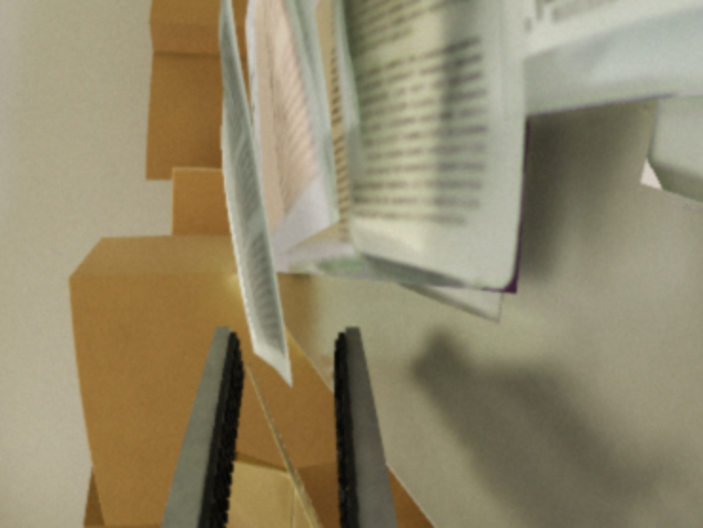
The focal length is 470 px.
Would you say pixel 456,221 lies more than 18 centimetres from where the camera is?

no

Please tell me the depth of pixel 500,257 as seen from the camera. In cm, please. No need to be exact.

7 centimetres

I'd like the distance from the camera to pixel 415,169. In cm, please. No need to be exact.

8 centimetres

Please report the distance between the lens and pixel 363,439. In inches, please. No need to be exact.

4 inches

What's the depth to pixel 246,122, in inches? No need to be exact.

5 inches

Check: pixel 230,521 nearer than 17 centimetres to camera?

no

